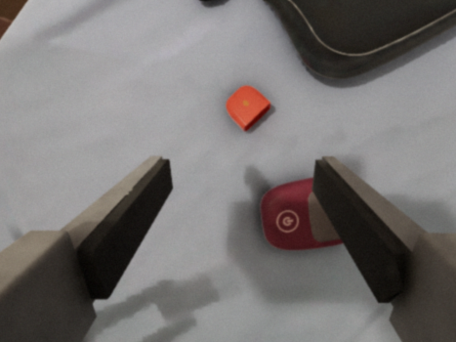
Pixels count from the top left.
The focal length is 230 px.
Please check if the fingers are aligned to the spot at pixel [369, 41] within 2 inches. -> No
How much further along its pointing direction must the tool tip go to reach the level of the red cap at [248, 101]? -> About 3.6 inches, forward only.
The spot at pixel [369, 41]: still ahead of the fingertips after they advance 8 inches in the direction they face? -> No
